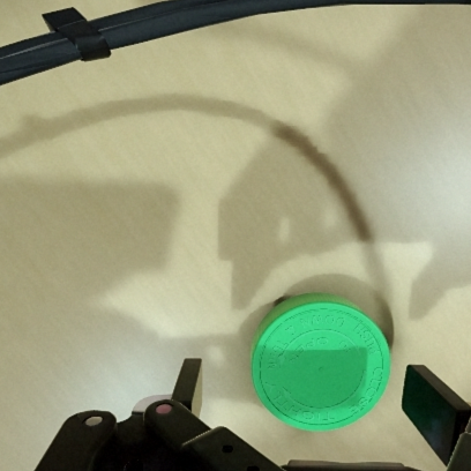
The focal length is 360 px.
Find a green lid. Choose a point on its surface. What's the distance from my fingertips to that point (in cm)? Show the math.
Where the fingertips would meet: pixel (297, 369), depth ≈ 16.7 cm
Green lid: pixel (341, 363), depth ≈ 17.9 cm
Forward = object depth − fingertip depth = 17.9 − 16.7 = 1.2 cm
Right of the fingertips ≈ 2.3 cm
Down from the fingertips ≈ 0.0 cm
Straight-line distance = √(forward² + right² + down²) = √(1.2² + 2.3² + 0.0²) = 2.6 cm
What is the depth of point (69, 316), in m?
0.20
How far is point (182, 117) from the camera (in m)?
0.17
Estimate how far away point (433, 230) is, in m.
0.18
